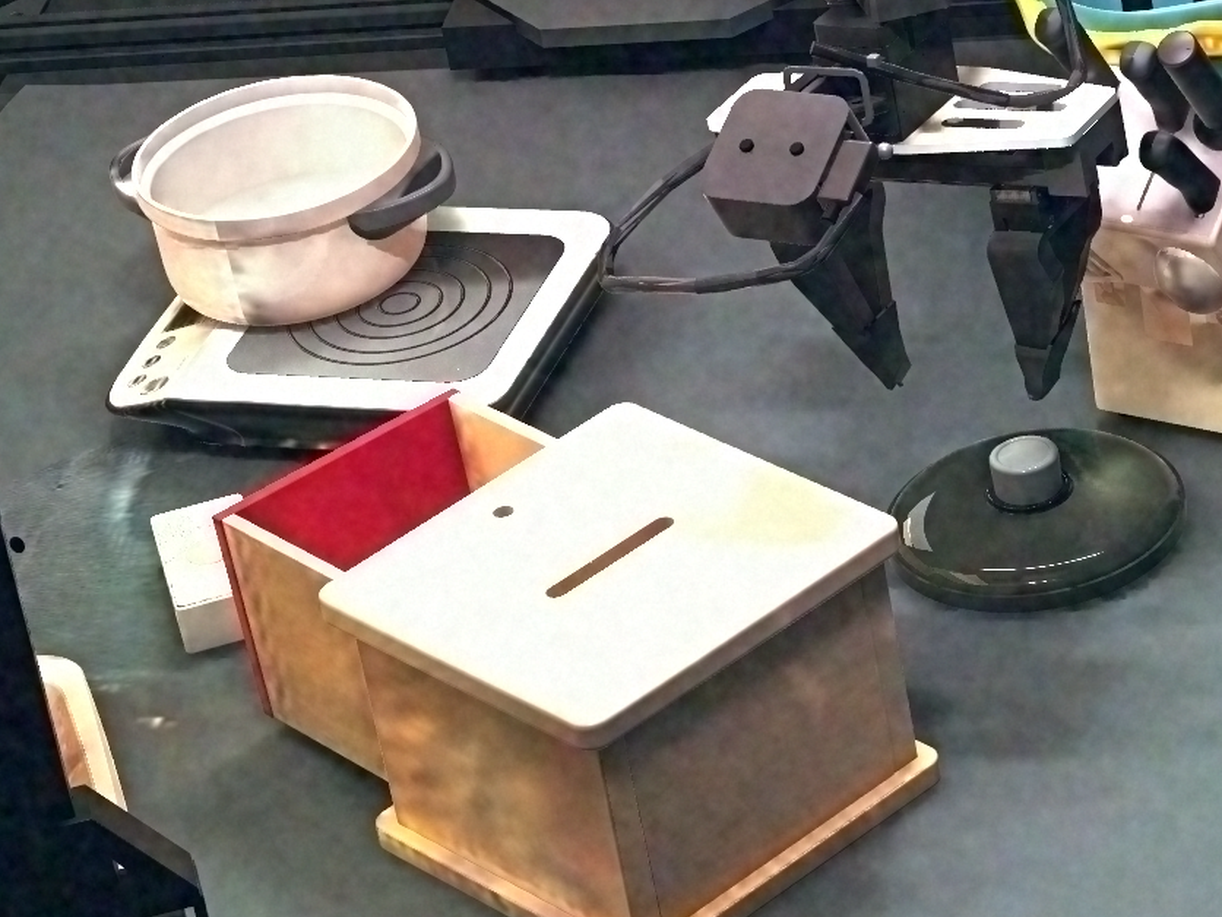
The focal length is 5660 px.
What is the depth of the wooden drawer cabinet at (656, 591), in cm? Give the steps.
True size: about 18.4 cm
Edge pixels: (387, 782), (812, 482)
Size in the image = sqrt((812 - 387)^2 + (782 - 482)^2) = 520 px
Distance from the camera = focal length * true size / size in the image = 5660 * 18.4 / 520 = 200.3 cm
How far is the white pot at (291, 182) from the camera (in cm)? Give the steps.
True size: about 12.0 cm
Edge pixels: (166, 275), (416, 117)
Size in the image = sqrt((416 - 166)^2 + (275 - 117)^2) = 296 px
Distance from the camera = focal length * true size / size in the image = 5660 * 12.0 / 296 = 229.5 cm
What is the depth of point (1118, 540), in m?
2.08
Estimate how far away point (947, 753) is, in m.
2.01
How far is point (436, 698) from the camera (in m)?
1.94
